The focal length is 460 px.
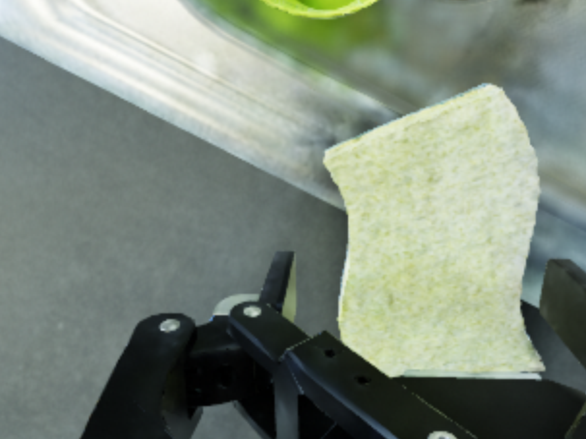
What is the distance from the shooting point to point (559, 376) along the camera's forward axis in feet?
0.650

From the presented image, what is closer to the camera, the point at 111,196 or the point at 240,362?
the point at 240,362

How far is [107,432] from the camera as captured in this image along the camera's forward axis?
8.2 centimetres

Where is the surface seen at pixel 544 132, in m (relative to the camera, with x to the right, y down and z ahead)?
(0.165, -0.057, 0.280)

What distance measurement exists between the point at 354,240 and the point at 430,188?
0.033 metres

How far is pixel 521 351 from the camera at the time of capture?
0.571 feet

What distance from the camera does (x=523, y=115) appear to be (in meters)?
0.278

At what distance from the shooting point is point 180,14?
162mm

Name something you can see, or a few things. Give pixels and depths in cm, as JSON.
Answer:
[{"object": "yellow sponge", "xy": [410, 265], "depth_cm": 16.6}]

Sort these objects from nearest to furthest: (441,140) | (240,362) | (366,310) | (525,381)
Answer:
1. (525,381)
2. (240,362)
3. (441,140)
4. (366,310)

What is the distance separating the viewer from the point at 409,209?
0.515 ft

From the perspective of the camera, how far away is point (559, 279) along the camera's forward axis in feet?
0.463

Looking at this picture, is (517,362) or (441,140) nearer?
(441,140)

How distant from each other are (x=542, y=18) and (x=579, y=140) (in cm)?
8.1

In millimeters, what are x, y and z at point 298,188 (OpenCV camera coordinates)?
(4, -13, 182)

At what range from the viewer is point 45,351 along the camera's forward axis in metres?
0.219

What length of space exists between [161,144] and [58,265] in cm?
7.2

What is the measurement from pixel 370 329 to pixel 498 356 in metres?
0.052
